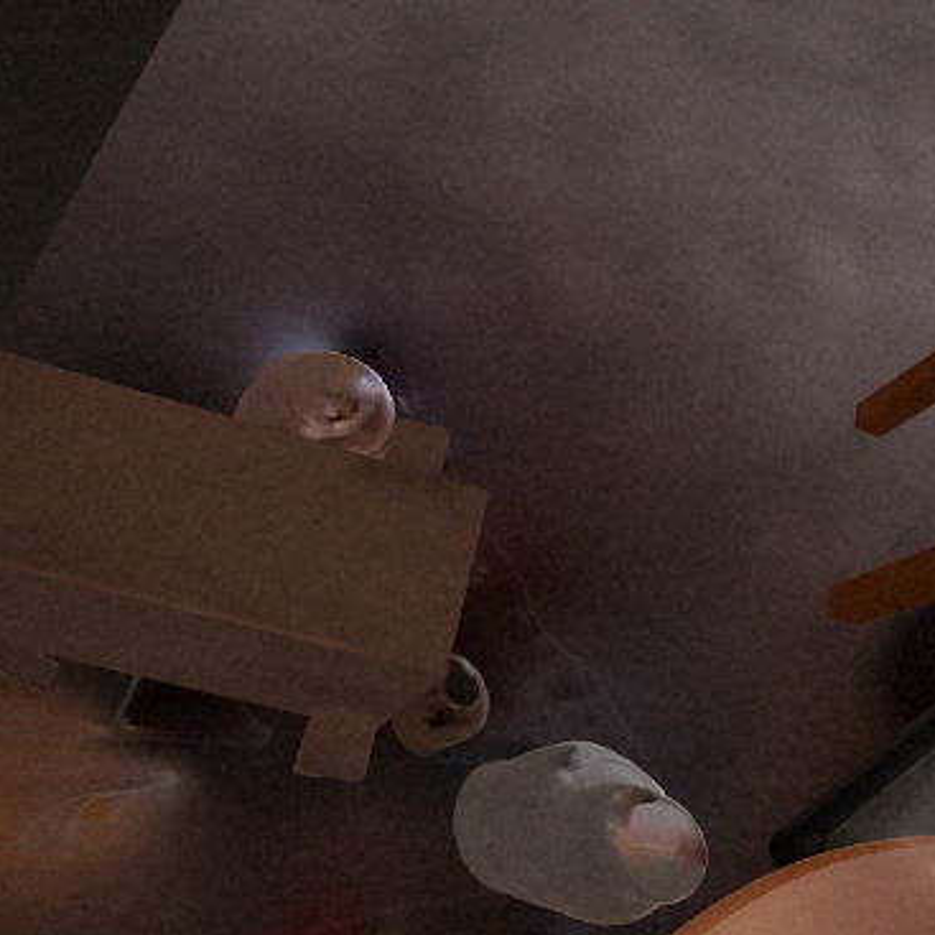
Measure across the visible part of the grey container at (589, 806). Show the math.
True size ≈ 12.6 cm
Opposite edges: (555, 911), (609, 749)
Apparent size = sqrt((609 - 555)^2 + (911 - 749)^2) = 171 px
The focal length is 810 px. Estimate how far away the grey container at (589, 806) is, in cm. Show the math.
Distance from the camera = focal length * true size / apparent size = 810 * 12.6 / 171 = 59.7 cm
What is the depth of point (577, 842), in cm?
55.5
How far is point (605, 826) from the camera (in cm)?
52.5
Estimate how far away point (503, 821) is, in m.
0.65
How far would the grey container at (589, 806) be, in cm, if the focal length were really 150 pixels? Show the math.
Distance from the camera = focal length * true size / apparent size = 150 * 12.6 / 171 = 11.1 cm
